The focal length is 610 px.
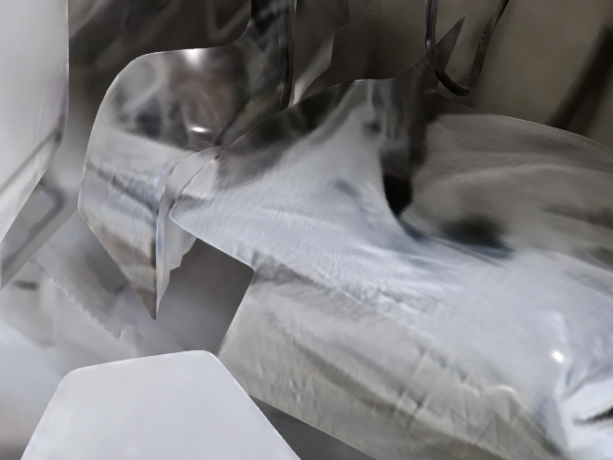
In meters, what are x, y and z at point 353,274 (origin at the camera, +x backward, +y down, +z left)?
(-0.202, 0.015, -0.016)

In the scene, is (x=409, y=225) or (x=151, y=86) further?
(x=151, y=86)

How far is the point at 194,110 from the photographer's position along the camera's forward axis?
25.6cm

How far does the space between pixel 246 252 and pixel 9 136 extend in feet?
0.43

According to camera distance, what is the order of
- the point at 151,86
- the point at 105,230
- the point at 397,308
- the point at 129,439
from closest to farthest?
1. the point at 129,439
2. the point at 397,308
3. the point at 151,86
4. the point at 105,230

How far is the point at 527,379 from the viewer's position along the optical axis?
0.532 feet

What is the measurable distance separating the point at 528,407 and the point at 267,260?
0.343 feet

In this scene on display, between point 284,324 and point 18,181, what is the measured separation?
0.16m

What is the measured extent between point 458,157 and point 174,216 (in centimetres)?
12.0

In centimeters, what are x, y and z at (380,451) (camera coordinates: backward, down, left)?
(-20.7, 7.6, -2.6)

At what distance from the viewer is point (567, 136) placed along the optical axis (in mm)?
259

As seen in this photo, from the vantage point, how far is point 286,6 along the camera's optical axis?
26.4 cm

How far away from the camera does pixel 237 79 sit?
0.864 ft

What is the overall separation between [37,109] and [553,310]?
0.777 feet

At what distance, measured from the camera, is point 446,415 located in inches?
7.04

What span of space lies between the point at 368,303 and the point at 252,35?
136 millimetres

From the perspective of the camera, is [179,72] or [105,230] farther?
[105,230]

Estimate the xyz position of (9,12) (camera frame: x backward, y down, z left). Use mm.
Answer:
(-255, -89, 122)

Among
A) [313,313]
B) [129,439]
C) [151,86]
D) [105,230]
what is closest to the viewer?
[129,439]

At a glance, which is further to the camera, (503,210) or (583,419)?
(503,210)

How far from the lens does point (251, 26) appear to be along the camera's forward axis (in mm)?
265

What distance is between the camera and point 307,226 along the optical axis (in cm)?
22.2

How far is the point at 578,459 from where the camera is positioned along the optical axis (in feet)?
0.55
